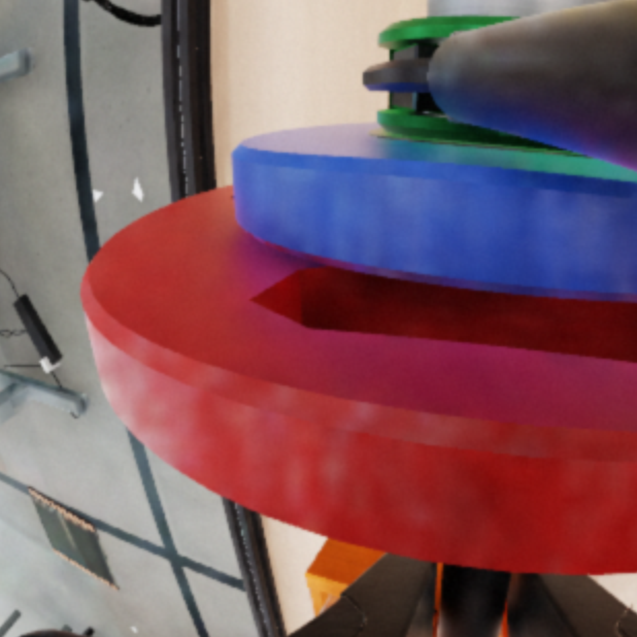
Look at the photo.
I'd like the distance from the camera to the spot at (207, 153). A rough figure will do.
=> 32 cm
what is distance of the spot at (293, 25) to the camera
A rough figure will do.
=> 27 cm
Of the spot at (207, 211) and the spot at (64, 211), which sits deeper in the scene?
=> the spot at (64, 211)
distance camera the spot at (541, 382)
A rough figure will do.
=> 3 cm
Quick one: depth of the spot at (269, 58)? A rough figure will do.
=> 29 cm
